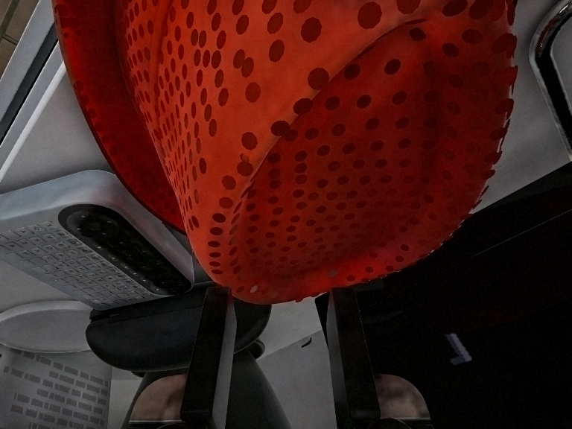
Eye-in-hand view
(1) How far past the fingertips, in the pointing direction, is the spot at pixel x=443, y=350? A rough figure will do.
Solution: 0.06 m in the pointing direction.
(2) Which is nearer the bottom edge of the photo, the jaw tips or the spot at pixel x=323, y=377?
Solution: The spot at pixel x=323, y=377 is closer to the bottom edge than the jaw tips.
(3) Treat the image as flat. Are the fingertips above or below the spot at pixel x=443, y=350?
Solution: The fingertips appear above the spot at pixel x=443, y=350 in the image.
